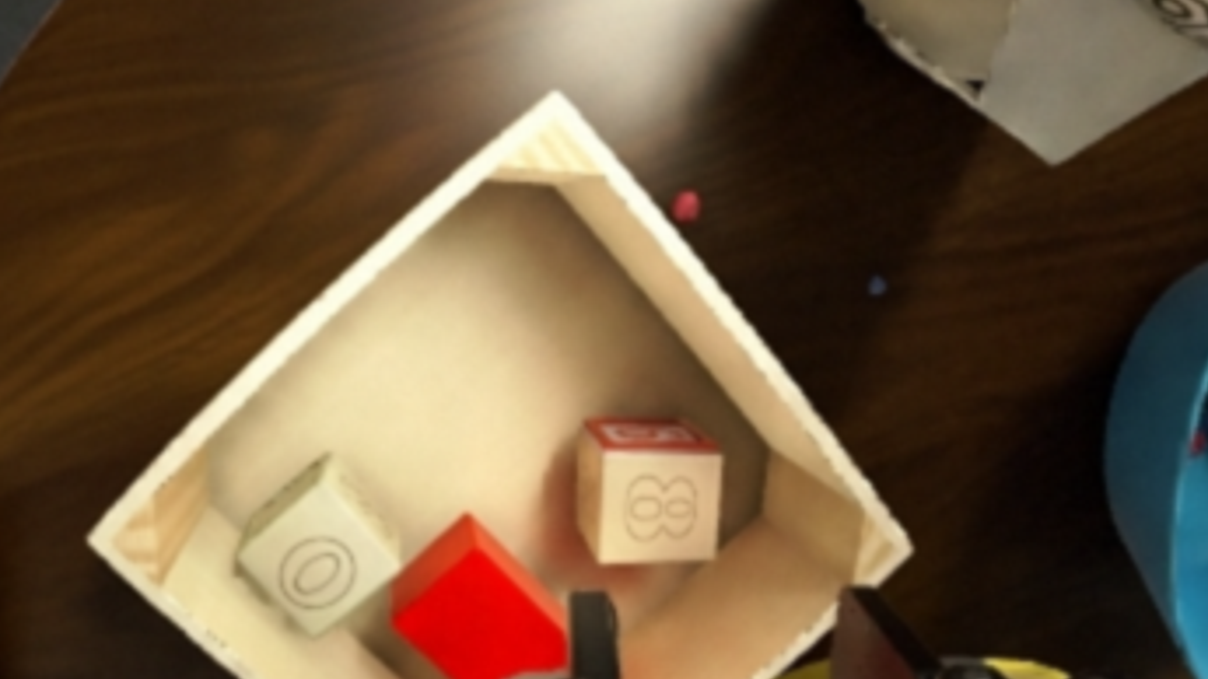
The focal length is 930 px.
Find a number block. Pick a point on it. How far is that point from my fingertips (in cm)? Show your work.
Where the fingertips would meet: pixel (718, 629), depth ≈ 17.1 cm
Number block: pixel (646, 498), depth ≈ 22.4 cm
Forward = object depth - fingertip depth = 22.4 - 17.1 = 5.3 cm
Right of the fingertips ≈ -1.1 cm
Down from the fingertips ≈ -2.3 cm
Total distance = √(forward² + right² + down²) = √(5.3² + (-1.1)² + (-2.3)²) = 5.9 cm
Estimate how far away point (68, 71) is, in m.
0.20
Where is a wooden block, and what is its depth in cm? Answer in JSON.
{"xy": [313, 519], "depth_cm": 21.0}
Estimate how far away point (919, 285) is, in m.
0.26
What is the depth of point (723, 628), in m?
0.24
